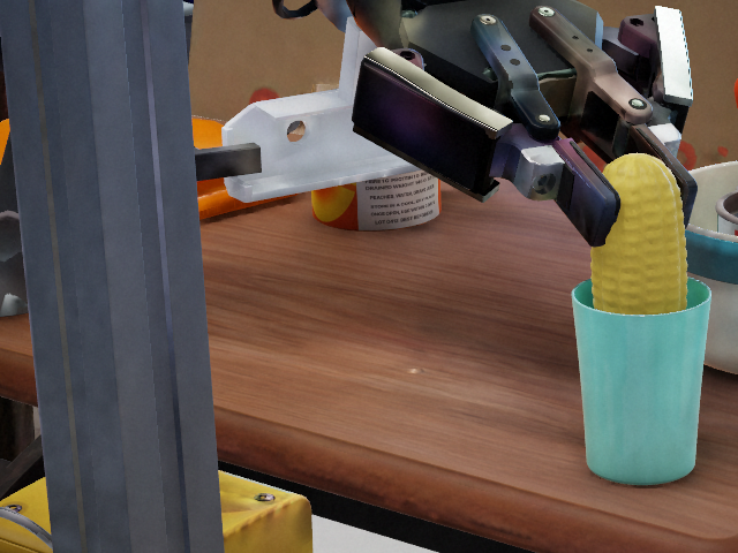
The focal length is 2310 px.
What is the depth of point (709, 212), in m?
0.986
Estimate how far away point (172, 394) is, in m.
0.551
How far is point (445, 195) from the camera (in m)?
1.171
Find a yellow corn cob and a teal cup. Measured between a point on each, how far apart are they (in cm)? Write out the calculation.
Yellow corn cob: pixel (652, 270), depth ≈ 79.0 cm
Teal cup: pixel (649, 410), depth ≈ 80.4 cm
Gap in the image plane ≈ 4.9 cm
Depth gap = 80.4 - 79.0 = 1.4 cm
Straight-line distance = √(gap in the image plane² + depth gap²) = √(4.9² + 1.4²) = 5.1 cm
